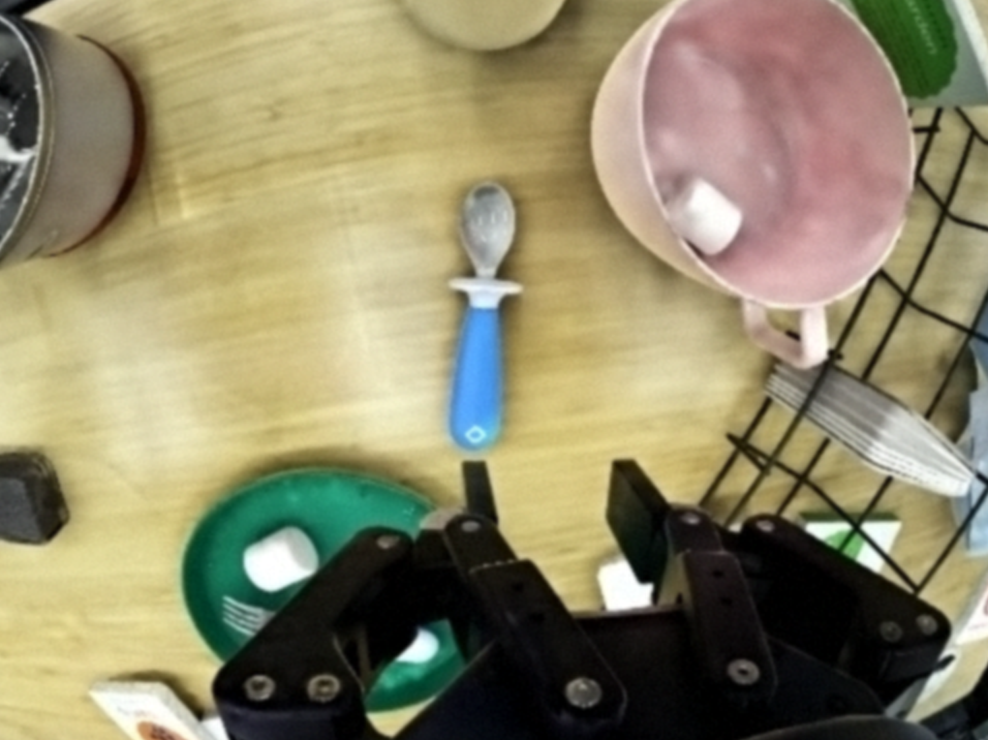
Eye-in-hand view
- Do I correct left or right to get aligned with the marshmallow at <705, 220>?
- Right
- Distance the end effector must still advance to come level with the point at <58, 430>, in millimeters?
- About 109 mm
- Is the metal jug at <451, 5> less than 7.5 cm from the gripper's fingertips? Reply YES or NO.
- NO
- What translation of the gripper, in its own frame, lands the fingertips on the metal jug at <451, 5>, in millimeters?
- 30 mm to the left, 165 mm up and 58 mm forward
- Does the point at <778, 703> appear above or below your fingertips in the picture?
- Below
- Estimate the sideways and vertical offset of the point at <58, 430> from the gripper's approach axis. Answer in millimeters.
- 260 mm to the left and 23 mm down
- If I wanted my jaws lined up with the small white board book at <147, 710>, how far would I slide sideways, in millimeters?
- 252 mm to the left
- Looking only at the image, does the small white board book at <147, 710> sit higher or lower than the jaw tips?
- Lower
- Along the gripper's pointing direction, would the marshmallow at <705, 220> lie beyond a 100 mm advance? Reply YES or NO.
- NO
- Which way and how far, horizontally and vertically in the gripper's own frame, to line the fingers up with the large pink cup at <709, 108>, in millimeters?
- 93 mm to the right and 143 mm up
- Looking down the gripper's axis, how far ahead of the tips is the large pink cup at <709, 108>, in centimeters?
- About 10.0 cm
